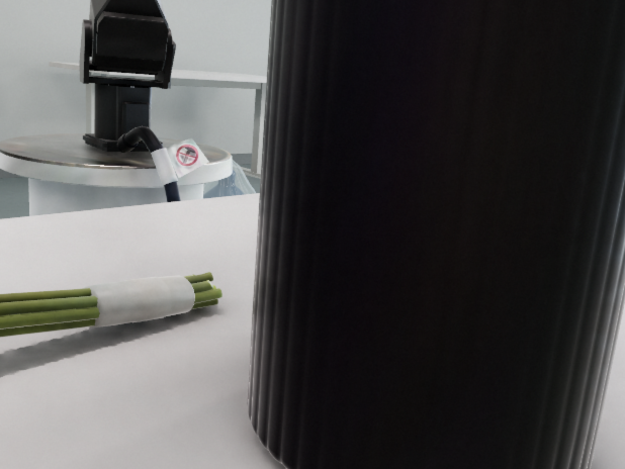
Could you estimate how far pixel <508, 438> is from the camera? I'd estimate 5.5 inches.
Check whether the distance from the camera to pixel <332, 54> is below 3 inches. No
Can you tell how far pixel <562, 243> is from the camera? The depth is 5.1 inches.
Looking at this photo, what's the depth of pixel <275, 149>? The depth is 6.0 inches.
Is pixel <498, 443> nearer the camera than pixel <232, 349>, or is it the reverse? Pixel <498, 443> is closest.
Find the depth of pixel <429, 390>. It's 5.3 inches away.
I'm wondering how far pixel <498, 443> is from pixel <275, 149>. About 3.1 inches apart.
